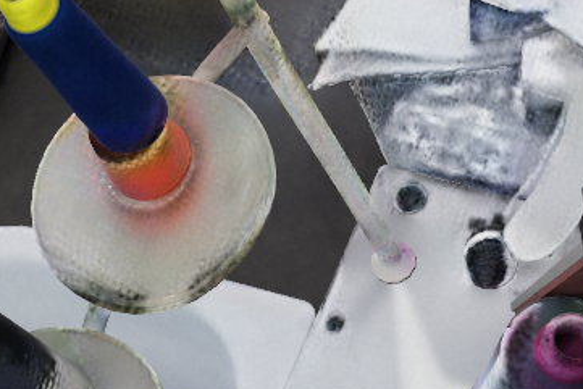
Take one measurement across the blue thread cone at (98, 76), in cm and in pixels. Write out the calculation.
Physical size ≈ 2.9 cm
Edge pixels: (64, 100), (127, 57)
Apparent size = sqrt((127 - 64)^2 + (100 - 57)^2) = 76 px
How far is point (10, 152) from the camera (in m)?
1.86
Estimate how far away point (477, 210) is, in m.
0.90
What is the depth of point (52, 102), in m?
1.87
